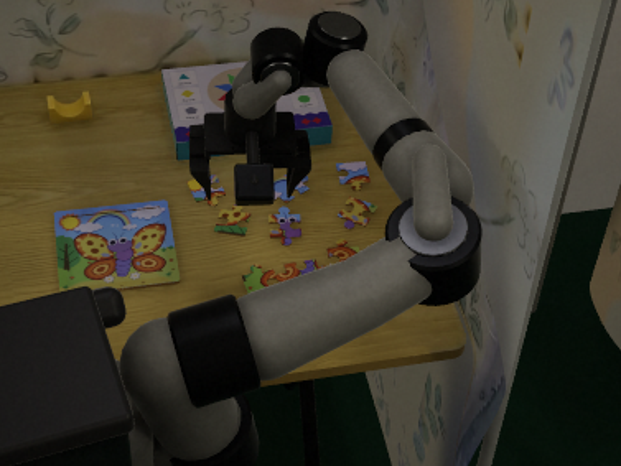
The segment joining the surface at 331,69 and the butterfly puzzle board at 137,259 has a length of 18 inches.
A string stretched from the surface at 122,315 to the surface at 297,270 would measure 22 inches.
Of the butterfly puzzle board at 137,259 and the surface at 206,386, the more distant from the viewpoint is the butterfly puzzle board at 137,259.
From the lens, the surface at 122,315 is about 40 inches away.
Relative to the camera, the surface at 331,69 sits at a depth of 49 inches.
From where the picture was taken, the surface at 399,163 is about 45 inches away.
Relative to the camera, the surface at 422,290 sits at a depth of 42 inches.
